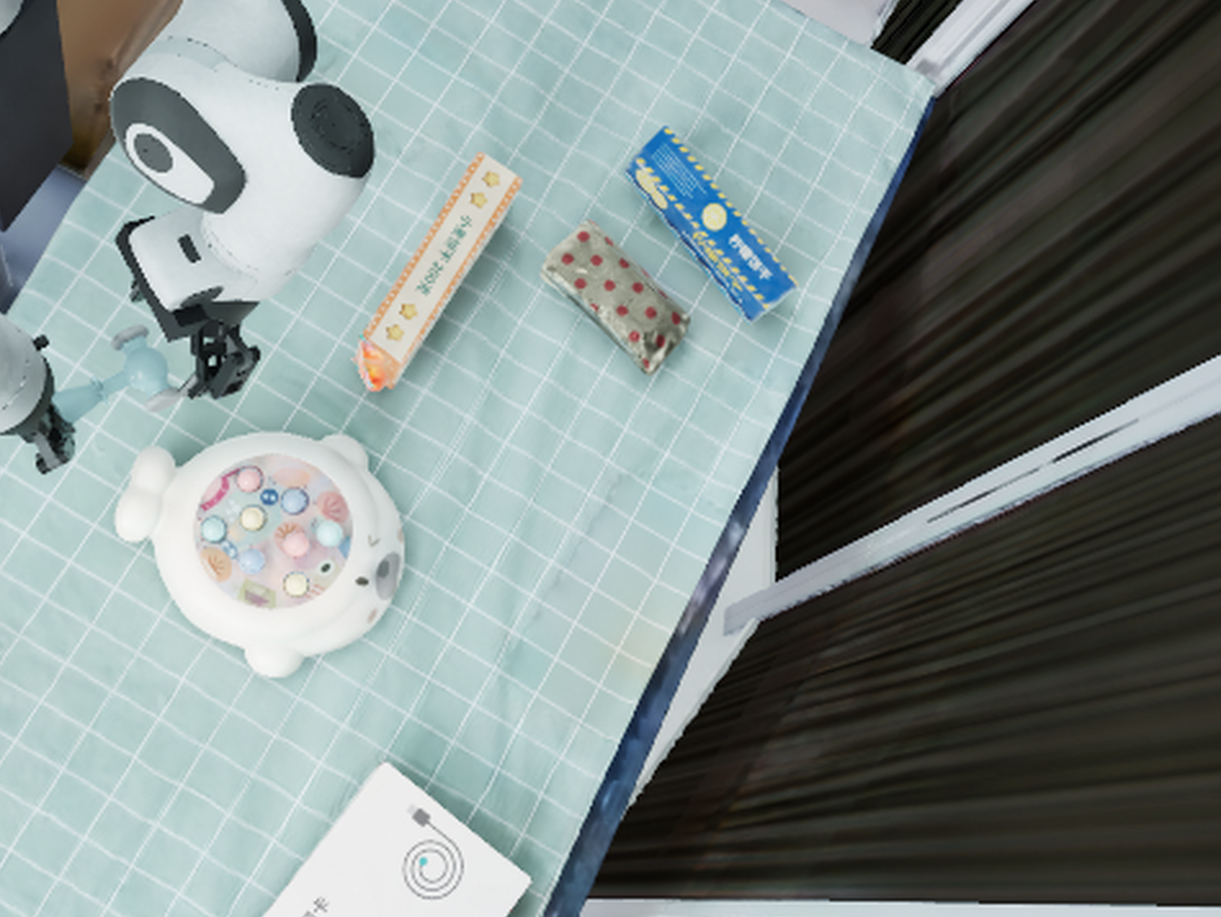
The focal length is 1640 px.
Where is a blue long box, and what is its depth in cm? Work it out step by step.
Location: (665, 166)
Opposite edges: (643, 147), (774, 306)
Size in pixels = sqrt((774 - 643)^2 + (306 - 147)^2) = 206 px
Real size: about 20.6 cm
Distance = focal length * real size / size in pixels = 1640 * 20.6 / 206 = 164.0 cm
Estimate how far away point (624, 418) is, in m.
1.603
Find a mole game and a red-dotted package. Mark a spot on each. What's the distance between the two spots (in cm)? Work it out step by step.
Mole game: at (271, 542), depth: about 145.5 cm
Red-dotted package: at (632, 297), depth: about 159.1 cm
Difference in the image plane: about 40.2 cm
Depth difference = 159.1 - 145.5 = 13.6 cm
Straight-line distance = sqrt(difference in the image plane^2 + depth difference^2) = sqrt(40.2^2 + 13.6^2) = 42.4 cm
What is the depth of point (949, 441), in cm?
171.9
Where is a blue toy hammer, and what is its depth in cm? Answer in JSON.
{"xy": [137, 369], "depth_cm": 138.9}
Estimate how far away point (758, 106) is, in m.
1.725
